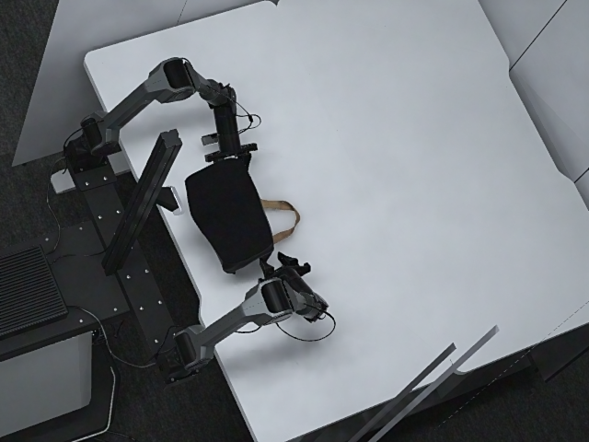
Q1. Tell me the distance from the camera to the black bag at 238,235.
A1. around 4.5m

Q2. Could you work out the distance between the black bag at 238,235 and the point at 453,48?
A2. around 1.0m

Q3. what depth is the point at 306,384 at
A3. around 4.6m

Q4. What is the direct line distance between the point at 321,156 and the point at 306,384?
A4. around 0.7m

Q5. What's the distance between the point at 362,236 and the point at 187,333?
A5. around 0.7m

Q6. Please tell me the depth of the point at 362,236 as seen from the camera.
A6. around 4.8m

